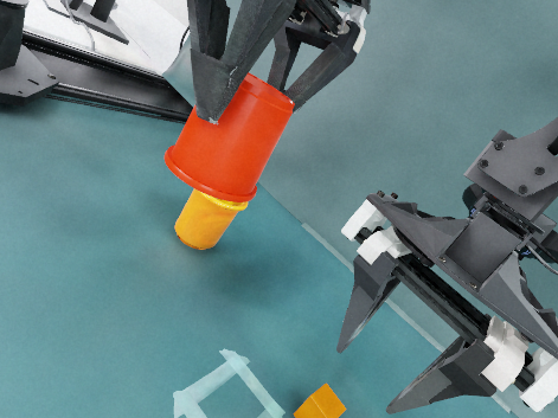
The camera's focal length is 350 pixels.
Checking: how far is pixel [351, 0] from my camera right now in mm?
242

The orange cube @ [315, 416] — depth in mm?
262

For this image, determine the depth of the red cup @ [231, 169]. Report lengths in mm.
210

How much distance separates the camera from pixel [393, 187] in mm?
552

Report the point-to-point distance between the red cup @ [231, 169] and pixel [61, 240]. Report lengths in mm.
175

Can you tell how far pixel [61, 240] is from the camera in mm?
300

Where along the depth axis is pixel [360, 34], counting from the camera in mm?
229

What's the distance to pixel [164, 392] from the camera position in mm?
241

